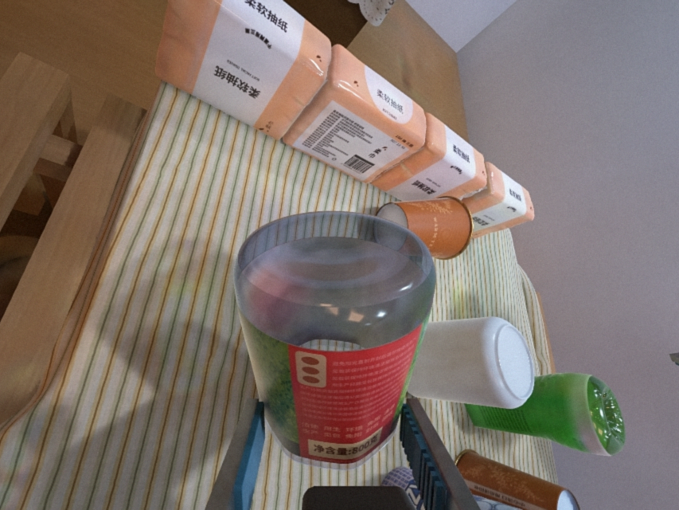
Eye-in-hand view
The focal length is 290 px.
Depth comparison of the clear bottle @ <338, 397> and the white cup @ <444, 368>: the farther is the white cup.
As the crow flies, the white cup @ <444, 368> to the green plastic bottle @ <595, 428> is fourteen centimetres.
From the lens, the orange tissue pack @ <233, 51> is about twenty centimetres away.
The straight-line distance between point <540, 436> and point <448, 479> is twenty-seven centimetres.
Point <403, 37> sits one hundred twenty-seven centimetres from the camera.
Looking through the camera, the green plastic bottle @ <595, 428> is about twenty-seven centimetres away.
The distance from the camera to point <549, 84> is one hundred eighteen centimetres.
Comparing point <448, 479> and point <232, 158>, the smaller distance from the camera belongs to point <448, 479>.
